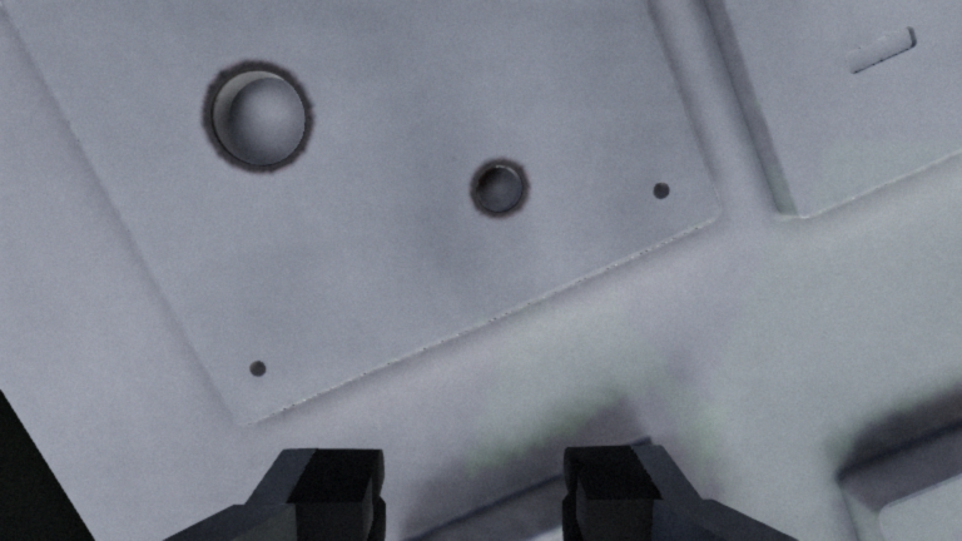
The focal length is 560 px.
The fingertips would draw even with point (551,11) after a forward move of 3.1 centimetres.
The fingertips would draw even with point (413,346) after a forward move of 3.0 centimetres.
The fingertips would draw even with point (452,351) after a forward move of 3.9 centimetres.
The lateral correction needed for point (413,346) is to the left.
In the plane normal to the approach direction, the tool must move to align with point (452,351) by 0.4 centimetres left and 1.0 centimetres up.
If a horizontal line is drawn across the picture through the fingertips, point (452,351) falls above it.
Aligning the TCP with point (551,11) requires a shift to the right.
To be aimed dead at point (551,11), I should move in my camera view up.
